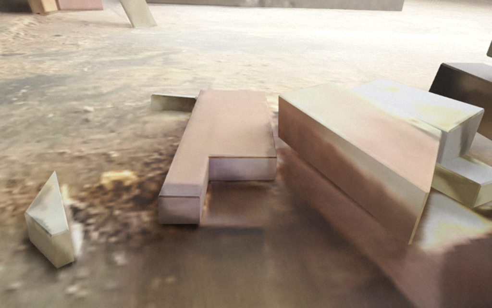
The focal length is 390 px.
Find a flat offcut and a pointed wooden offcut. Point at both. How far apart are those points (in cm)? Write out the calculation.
Flat offcut: at (224, 134), depth ~ 39.2 cm
Pointed wooden offcut: at (51, 215), depth ~ 26.5 cm
Gap in the image plane ~ 12.7 cm
Depth gap = 39.2 - 26.5 = 12.7 cm
Straight-line distance = sqrt(gap in the image plane**2 + depth gap**2) = sqrt(12.7**2 + 12.7**2) = 18.0 cm
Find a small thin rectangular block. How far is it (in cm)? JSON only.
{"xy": [188, 104], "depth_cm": 50.1}
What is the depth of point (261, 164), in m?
0.36
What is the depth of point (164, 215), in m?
0.30
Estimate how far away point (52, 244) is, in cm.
24.8
